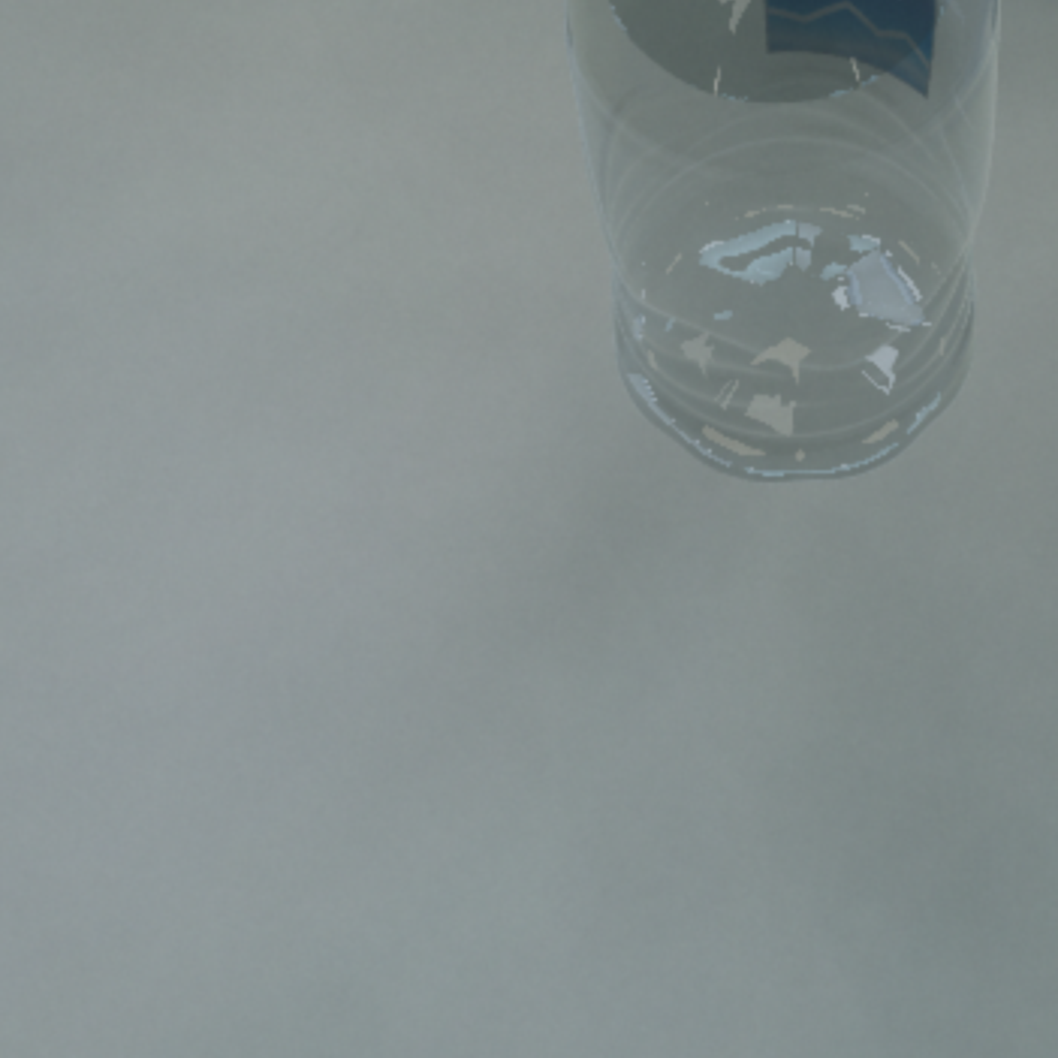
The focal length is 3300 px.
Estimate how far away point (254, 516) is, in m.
0.530
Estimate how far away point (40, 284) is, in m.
0.549
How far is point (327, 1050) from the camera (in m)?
0.492
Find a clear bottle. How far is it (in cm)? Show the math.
Pixel: (743, 302)
Edge pixels: (587, 178), (991, 148)
Apparent span = √((991 - 587)² + (178 - 148)²) = 405 px
Actual span ≈ 5.8 cm
Distance = focal length · actual span / apparent span = 3300 · 5.8 / 405 = 47.3 cm
